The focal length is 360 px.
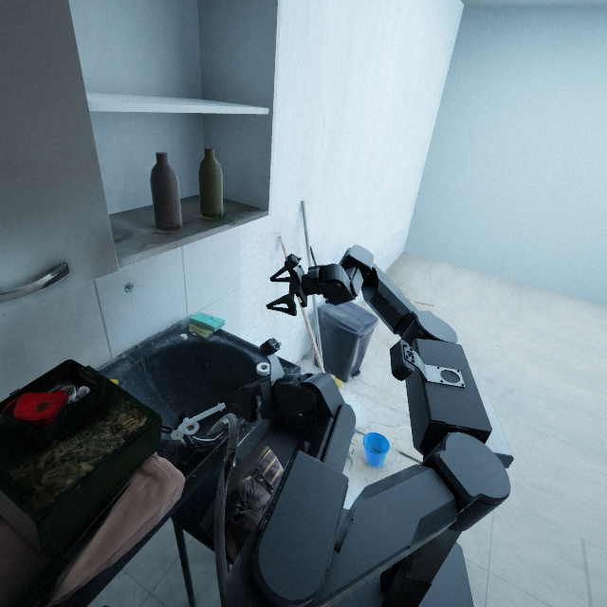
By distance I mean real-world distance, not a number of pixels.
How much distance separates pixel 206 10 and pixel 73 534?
1.295 metres

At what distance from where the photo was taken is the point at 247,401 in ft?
2.096

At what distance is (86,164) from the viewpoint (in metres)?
0.605

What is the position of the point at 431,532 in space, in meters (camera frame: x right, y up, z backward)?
(0.177, -0.318, -0.496)

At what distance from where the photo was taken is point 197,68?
1.062m

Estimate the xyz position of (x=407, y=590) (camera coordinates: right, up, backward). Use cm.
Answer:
(32.0, -88.3, -109.7)

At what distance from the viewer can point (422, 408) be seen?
2.320 feet

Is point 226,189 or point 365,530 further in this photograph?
point 226,189

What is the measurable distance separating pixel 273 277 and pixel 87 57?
65.8 cm

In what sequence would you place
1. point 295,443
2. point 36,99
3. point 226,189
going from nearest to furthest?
point 36,99 → point 226,189 → point 295,443

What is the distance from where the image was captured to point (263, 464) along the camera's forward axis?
113.7cm

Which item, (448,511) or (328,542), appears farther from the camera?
(448,511)

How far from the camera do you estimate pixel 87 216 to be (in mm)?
635

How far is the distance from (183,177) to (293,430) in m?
1.132

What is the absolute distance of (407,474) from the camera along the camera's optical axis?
1.806 feet

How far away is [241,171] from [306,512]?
1.006 metres

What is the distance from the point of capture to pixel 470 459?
23.12 inches
